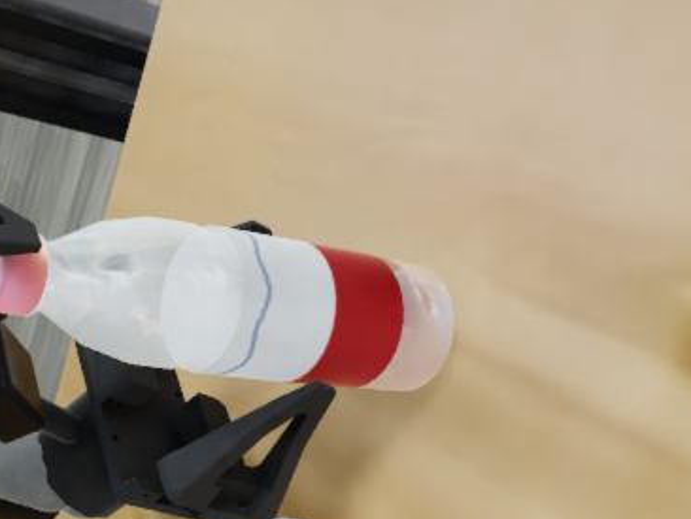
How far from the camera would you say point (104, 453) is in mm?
508

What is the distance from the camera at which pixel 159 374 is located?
0.58 metres

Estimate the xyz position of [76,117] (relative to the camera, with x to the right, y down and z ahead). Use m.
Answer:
(-0.227, -0.120, 0.966)

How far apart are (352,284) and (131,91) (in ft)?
1.78

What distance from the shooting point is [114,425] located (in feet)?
1.70

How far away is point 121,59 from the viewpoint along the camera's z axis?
0.95m

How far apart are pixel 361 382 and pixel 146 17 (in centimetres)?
59.6

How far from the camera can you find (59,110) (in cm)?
95.4

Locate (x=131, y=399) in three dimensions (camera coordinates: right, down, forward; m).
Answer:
(-0.099, 0.064, 0.523)

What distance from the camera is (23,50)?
92.4cm

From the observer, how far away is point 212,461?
477 millimetres

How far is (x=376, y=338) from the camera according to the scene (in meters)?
0.50

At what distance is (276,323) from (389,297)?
0.204 feet
